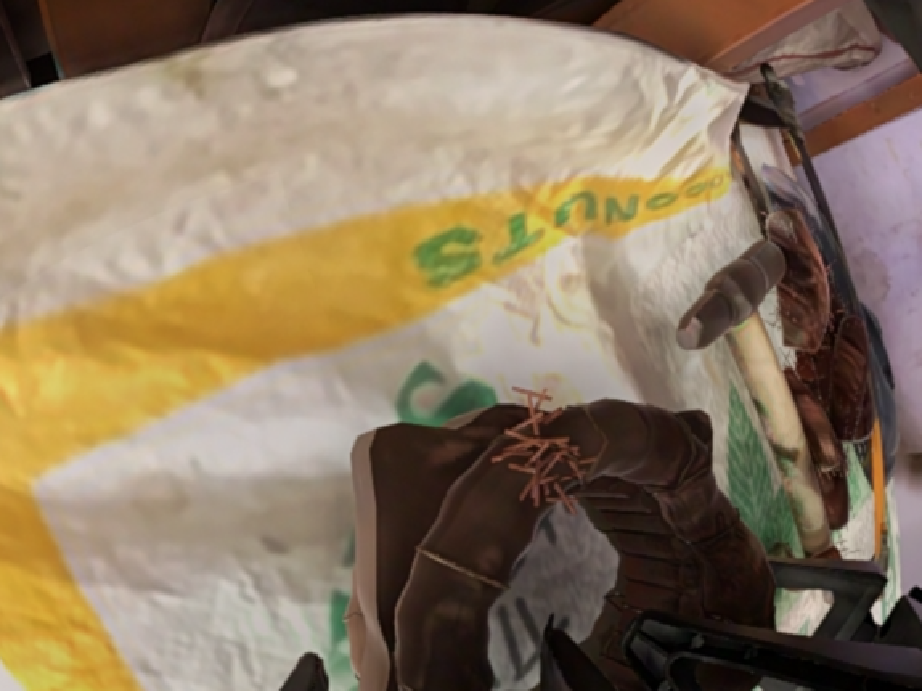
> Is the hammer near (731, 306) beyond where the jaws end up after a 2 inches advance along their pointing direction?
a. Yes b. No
a
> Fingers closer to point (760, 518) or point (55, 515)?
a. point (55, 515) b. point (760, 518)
a
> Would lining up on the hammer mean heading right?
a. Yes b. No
a
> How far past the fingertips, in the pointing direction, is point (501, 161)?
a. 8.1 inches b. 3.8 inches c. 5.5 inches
b
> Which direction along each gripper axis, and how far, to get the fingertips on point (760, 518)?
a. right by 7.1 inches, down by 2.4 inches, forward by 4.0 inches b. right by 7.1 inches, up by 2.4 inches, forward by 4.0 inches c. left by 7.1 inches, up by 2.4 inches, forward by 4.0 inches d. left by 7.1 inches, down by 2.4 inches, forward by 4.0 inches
a
